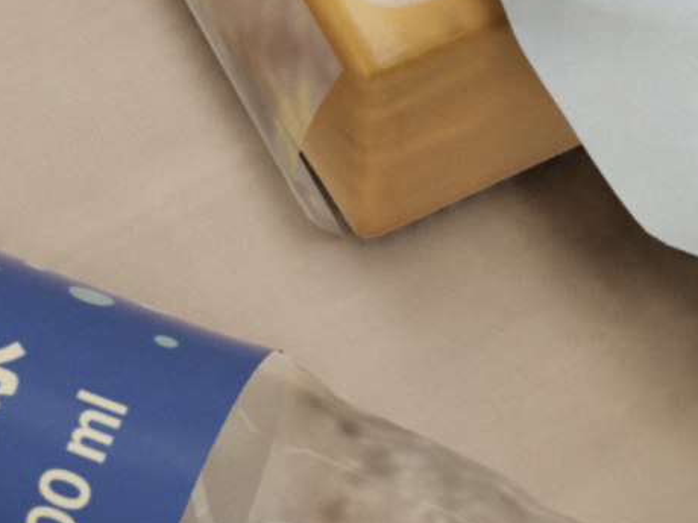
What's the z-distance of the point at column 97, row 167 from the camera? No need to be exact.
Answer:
28 inches
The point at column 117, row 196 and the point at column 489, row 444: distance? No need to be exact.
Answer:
3 inches
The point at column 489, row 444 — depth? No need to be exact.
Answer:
27 inches
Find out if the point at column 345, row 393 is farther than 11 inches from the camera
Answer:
yes
